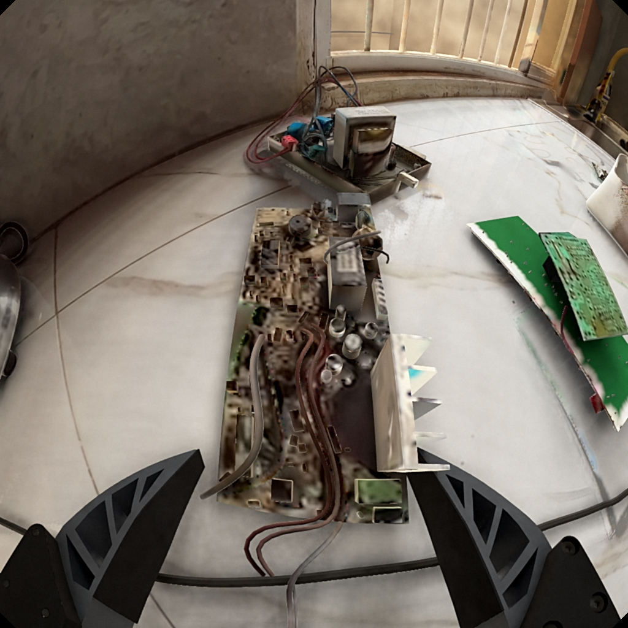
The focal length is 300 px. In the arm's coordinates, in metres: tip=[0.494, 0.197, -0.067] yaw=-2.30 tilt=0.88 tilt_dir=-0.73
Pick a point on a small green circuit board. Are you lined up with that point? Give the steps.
Small green circuit board: at (578, 273)
Where the gripper would land, going straight down: (304, 465)
Gap right in the image ≈ 0.162 m
Gap up in the image ≈ 0.082 m
Image right, in the arm's axes = (cos(yaw), sin(yaw)) = (cos(-2.30), sin(-2.30)) = (-0.666, -0.746)
Image up, in the arm's axes = (-sin(yaw), cos(yaw)) = (0.746, -0.666)
Move = gap right × image right + gap up × image up = 0.162 × (-0.666, -0.746) + 0.082 × (0.746, -0.666) = (-0.047, -0.175) m
Goal = tip + move = (0.494, 0.197) + (-0.047, -0.175) = (0.447, 0.022) m
Distance to move = √((-0.047)² + (-0.175)²) = 0.181 m
Lined up (within 0.02 m)? 0.181 ≥ 0.02, so no
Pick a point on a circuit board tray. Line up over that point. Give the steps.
Circuit board tray: at (379, 164)
Where the gripper would land, going straight down: (304, 465)
Gap right in the image ≈ 0.056 m
Gap up in the image ≈ 0.204 m
Image right, in the arm's axes = (cos(yaw), sin(yaw)) = (cos(-2.30), sin(-2.30)) = (-0.666, -0.746)
Image up, in the arm's axes = (-sin(yaw), cos(yaw)) = (0.746, -0.666)
Move = gap right × image right + gap up × image up = 0.056 × (-0.666, -0.746) + 0.204 × (0.746, -0.666) = (0.115, -0.178) m
Goal = tip + move = (0.494, 0.197) + (0.115, -0.178) = (0.609, 0.019) m
Distance to move = √(0.115² + (-0.178)²) = 0.212 m
Lined up before moving (within 0.02 m)? 0.212 ≥ 0.02, so no
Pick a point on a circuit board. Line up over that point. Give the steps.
Circuit board: at (306, 355)
Where the gripper would land, going straight down: (304, 465)
Gap right in the image ≈ 0.001 m
Gap up in the image ≈ 0.047 m
Image right, in the arm's axes = (cos(yaw), sin(yaw)) = (cos(-2.30), sin(-2.30)) = (-0.666, -0.746)
Image up, in the arm's axes = (-sin(yaw), cos(yaw)) = (0.746, -0.666)
Move = gap right × image right + gap up × image up = 0.001 × (-0.666, -0.746) + 0.047 × (0.746, -0.666) = (0.034, -0.032) m
Goal = tip + move = (0.494, 0.197) + (0.034, -0.032) = (0.528, 0.165) m
Distance to move = √(0.034² + (-0.032)²) = 0.047 m
Lined up before moving (within 0.02 m)? 0.047 ≥ 0.02, so no
